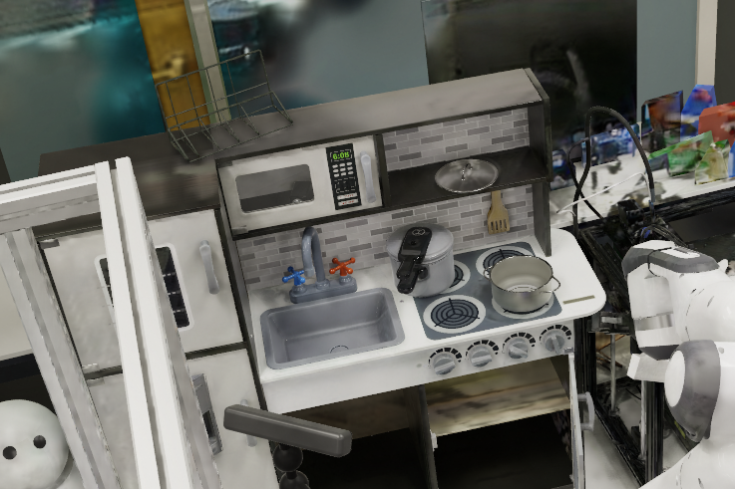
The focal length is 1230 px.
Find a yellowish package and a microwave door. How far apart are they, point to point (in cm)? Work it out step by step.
Yellowish package: at (713, 169), depth ~ 268.9 cm
Microwave door: at (288, 195), depth ~ 220.8 cm
Difference in the image plane ~ 86.3 cm
Depth difference = 268.9 - 220.8 = 48.1 cm
Distance = sqrt(difference in the image plane**2 + depth difference**2) = sqrt(86.3**2 + 48.1**2) = 98.8 cm
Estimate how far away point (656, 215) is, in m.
2.548
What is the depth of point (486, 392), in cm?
253.0
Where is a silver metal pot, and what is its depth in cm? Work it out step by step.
Pixel: (531, 283)
Edge pixels: (492, 297), (551, 267)
Span in the image = sqrt((551 - 492)**2 + (297 - 267)**2) = 66 px
True span ~ 12.5 cm
Depth = focal length * true span / span in the image = 1230 * 12.5 / 66 = 233.0 cm
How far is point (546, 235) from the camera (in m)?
2.417
